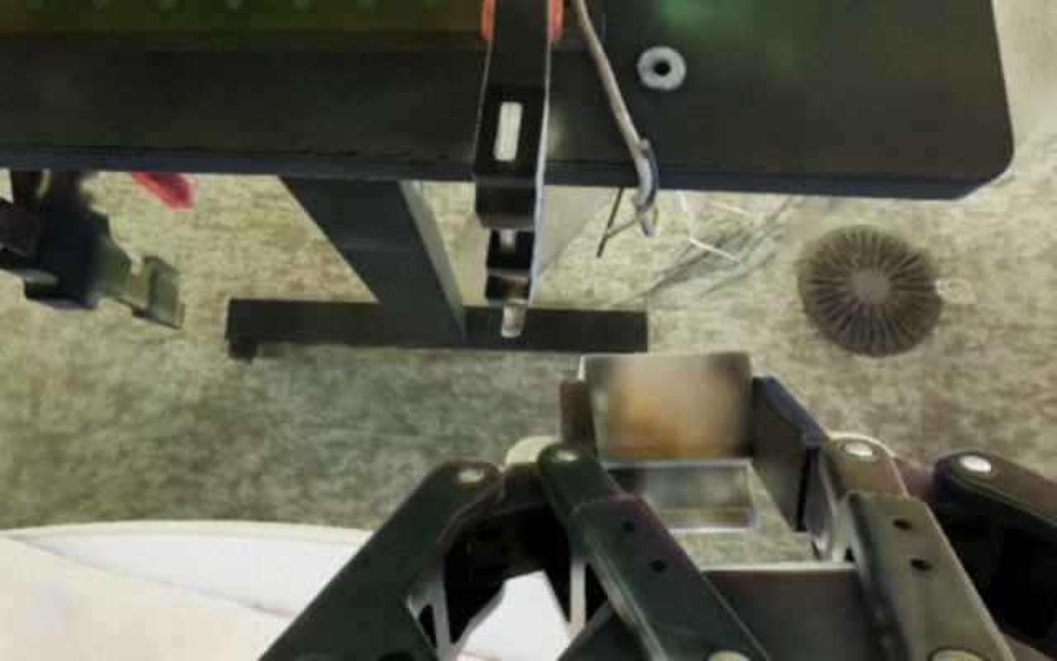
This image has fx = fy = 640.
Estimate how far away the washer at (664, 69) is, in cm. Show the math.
Real span ~ 1.9 cm
Opposite edges: (637, 69), (685, 69)
Apparent span = 685 - 637 = 48 px
Distance = focal length * real span / apparent span = 640 * 1.9 / 48 = 25.3 cm
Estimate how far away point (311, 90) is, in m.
0.254
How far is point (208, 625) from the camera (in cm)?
22.6
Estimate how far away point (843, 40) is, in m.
0.261
